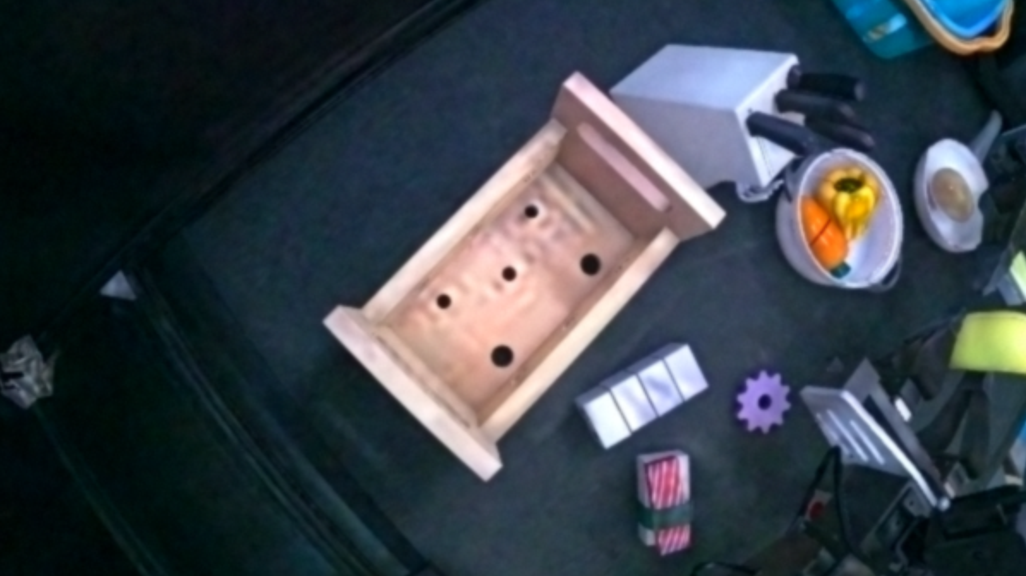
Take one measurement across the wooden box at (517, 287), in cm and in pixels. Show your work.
Real span ≈ 20.1 cm
Opposite edges: (401, 404), (658, 147)
Apparent span = √((658 - 401)² + (404 - 147)²) = 363 px
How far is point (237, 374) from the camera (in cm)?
39.8
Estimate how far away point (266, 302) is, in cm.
40.8
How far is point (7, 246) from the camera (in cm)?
26.4
